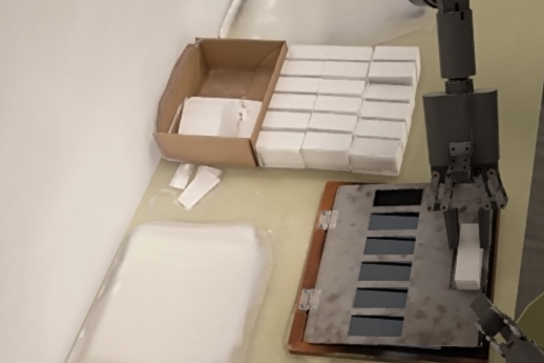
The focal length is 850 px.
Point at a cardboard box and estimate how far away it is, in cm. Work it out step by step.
Pixel: (256, 57)
Opposite edges: (165, 86), (267, 111)
Size in the image = √((267 - 165)² + (111 - 86)²) = 105 px
Actual size ≈ 18.2 cm
Distance = focal length × actual size / size in the image = 850 × 18.2 / 105 = 147.3 cm
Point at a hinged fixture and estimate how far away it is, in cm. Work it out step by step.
Pixel: (434, 265)
Opposite edges: (306, 264), (495, 280)
Size in the image = √((495 - 306)² + (280 - 264)²) = 190 px
Actual size ≈ 27.4 cm
Distance = focal length × actual size / size in the image = 850 × 27.4 / 190 = 122.6 cm
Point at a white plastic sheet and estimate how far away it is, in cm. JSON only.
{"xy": [212, 300], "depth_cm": 123.8}
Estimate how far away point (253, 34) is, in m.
1.604
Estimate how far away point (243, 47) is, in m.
1.514
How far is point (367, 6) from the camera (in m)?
1.613
